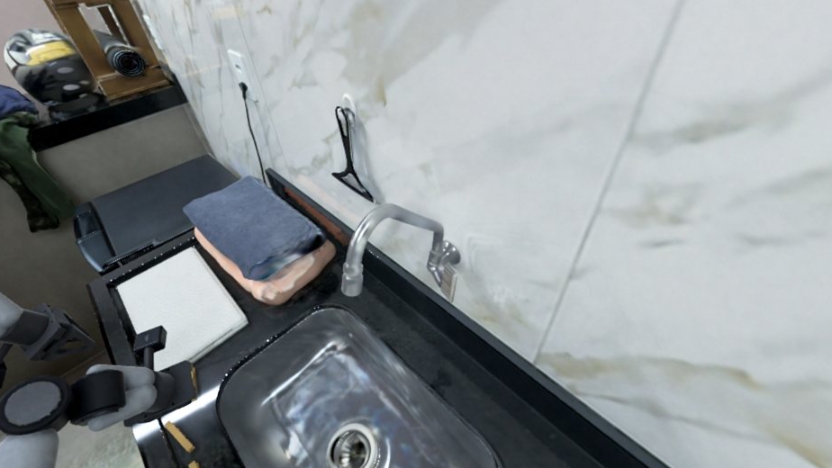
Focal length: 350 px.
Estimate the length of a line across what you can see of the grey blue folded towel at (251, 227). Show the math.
Physical span ≈ 22.4 cm
Edge pixels: (223, 255), (282, 197)
Span in the image = √((282 - 223)² + (255 - 197)²) = 83 px
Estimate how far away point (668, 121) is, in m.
0.29
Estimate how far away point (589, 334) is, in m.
0.47
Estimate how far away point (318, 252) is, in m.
0.93
